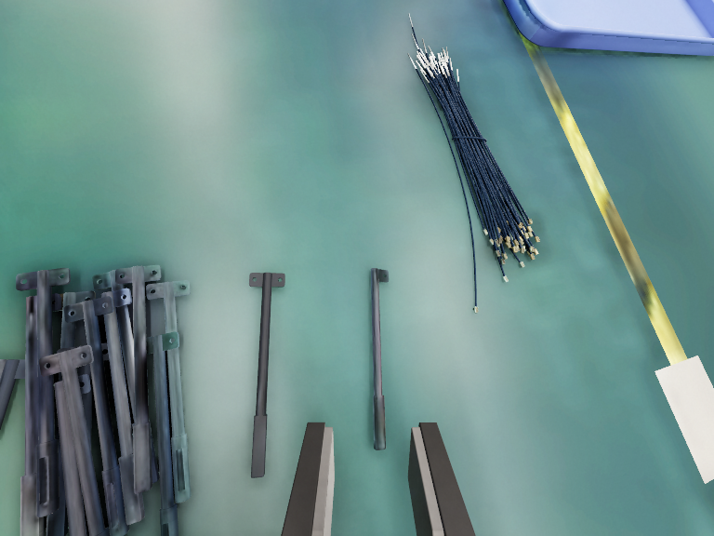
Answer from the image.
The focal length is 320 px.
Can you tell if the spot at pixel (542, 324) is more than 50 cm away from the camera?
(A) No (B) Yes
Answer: A
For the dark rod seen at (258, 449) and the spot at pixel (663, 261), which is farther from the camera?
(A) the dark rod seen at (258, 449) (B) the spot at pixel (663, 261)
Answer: B
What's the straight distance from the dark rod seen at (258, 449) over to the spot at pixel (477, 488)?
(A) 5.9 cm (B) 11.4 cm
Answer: B
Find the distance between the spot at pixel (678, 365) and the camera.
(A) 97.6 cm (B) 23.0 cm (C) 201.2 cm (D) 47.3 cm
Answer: B
